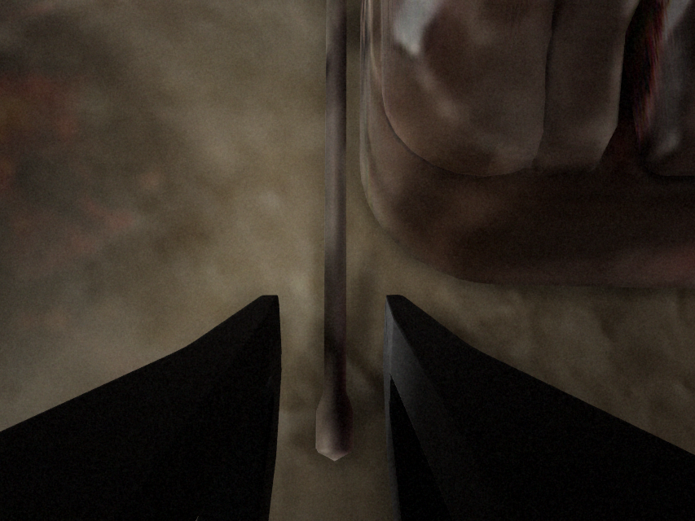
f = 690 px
the spot at x=678, y=20 depth from viewpoint: 8.9 centimetres
the spot at x=521, y=196 observed depth: 10.1 centimetres
camera depth of the spot at x=230, y=379: 7.2 centimetres
farther item, the spot at x=637, y=260 vs the spot at x=651, y=97: the spot at x=637, y=260
estimated 3D distance, the spot at x=651, y=97 to the spot at x=230, y=379: 6.8 centimetres
the spot at x=367, y=139 camera range: 12.9 centimetres
dist the spot at x=552, y=227 to the spot at x=678, y=20: 3.4 centimetres
